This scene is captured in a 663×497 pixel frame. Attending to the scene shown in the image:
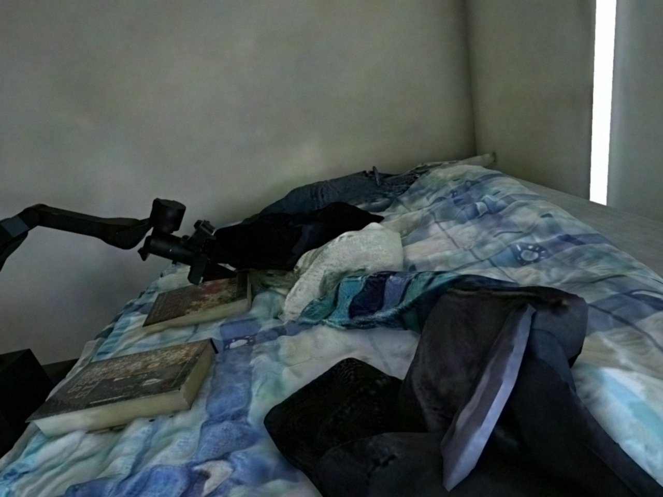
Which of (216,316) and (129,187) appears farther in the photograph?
(129,187)

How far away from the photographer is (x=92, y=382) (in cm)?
62.4

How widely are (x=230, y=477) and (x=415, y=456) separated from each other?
9.82 inches

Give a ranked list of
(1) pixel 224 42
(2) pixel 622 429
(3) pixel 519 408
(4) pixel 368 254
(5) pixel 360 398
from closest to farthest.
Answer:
(2) pixel 622 429 → (3) pixel 519 408 → (5) pixel 360 398 → (4) pixel 368 254 → (1) pixel 224 42

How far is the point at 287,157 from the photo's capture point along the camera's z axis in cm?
172.3

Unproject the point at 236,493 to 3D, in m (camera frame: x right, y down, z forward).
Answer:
(-0.106, 0.274, 0.416)

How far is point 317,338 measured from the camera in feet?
2.20

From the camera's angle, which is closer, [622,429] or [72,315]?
[622,429]

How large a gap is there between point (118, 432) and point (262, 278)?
17.94 inches

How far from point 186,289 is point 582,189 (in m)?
1.22

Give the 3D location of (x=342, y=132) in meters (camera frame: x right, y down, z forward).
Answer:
(0.049, -0.534, 1.718)

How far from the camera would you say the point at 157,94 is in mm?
1563

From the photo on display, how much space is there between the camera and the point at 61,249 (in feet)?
5.67

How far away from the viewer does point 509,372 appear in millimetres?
298

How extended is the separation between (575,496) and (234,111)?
65.89 inches

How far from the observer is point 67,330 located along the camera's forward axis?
1.86m

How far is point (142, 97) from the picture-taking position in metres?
1.56
